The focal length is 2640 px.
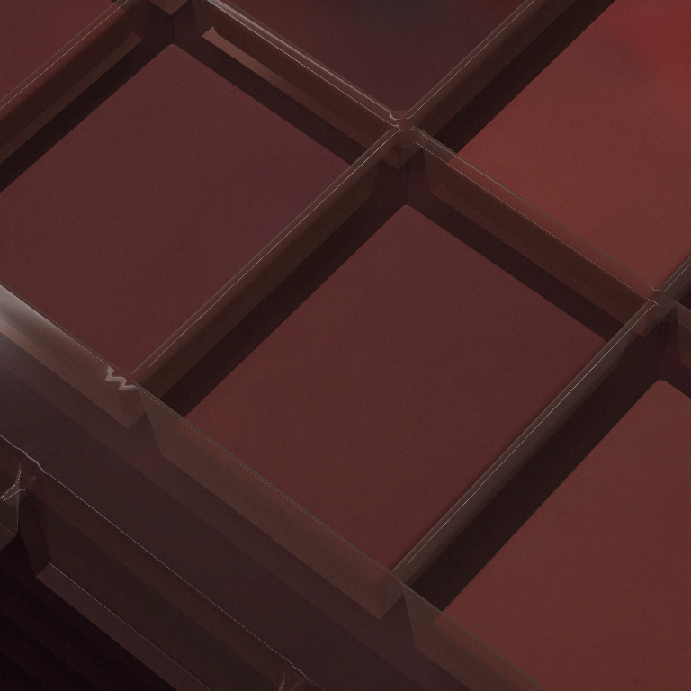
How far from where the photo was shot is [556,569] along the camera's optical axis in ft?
1.793

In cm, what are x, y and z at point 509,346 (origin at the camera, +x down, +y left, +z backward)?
(0.0, -3.6, -57.6)

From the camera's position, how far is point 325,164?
0.602 meters

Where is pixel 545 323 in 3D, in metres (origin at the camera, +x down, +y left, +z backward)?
(-0.005, -0.044, -0.579)

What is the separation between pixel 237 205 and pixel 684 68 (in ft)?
0.364

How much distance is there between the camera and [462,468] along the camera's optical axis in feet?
1.835

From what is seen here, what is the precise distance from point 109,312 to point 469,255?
81 mm

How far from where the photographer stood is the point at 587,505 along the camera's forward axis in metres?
0.555

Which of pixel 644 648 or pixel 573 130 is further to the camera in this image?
pixel 573 130

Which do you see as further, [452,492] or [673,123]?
[673,123]

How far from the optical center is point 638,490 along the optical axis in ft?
1.827

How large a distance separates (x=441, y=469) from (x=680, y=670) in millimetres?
67

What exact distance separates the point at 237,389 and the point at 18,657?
0.549ft

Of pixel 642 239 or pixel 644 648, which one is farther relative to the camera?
pixel 642 239

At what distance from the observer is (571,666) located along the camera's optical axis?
0.535 metres

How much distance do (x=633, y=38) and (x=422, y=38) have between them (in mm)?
50

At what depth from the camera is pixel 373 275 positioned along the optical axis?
586 mm

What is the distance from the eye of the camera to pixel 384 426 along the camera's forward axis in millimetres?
565

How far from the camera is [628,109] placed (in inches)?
24.08

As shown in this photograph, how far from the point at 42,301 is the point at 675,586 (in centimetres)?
15.2

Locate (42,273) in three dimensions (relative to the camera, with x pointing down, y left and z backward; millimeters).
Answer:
(-16, 67, -586)
